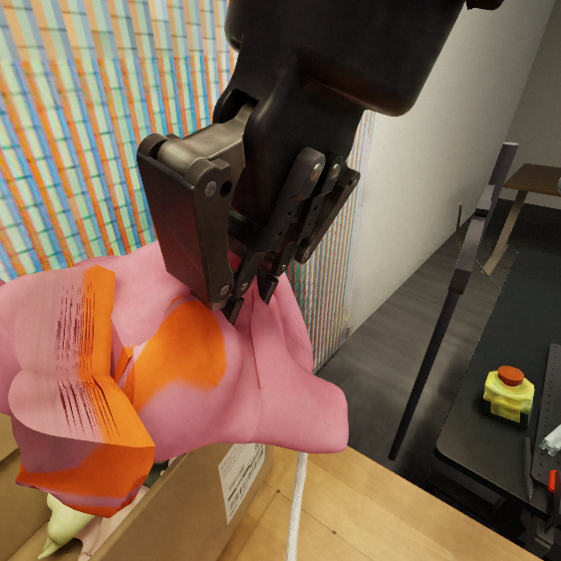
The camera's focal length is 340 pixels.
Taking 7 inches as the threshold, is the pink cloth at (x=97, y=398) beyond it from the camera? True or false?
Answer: false
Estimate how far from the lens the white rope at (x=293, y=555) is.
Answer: 16.0 inches
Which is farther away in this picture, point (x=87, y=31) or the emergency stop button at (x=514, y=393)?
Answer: the emergency stop button at (x=514, y=393)
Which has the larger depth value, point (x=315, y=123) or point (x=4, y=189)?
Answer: point (x=4, y=189)
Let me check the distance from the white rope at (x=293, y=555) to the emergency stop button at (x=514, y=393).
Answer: 22.6 inches
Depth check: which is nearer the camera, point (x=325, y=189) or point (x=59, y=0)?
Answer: point (x=325, y=189)
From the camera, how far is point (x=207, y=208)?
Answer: 3.9 inches
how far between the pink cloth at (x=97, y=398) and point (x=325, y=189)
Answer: 4.8 inches
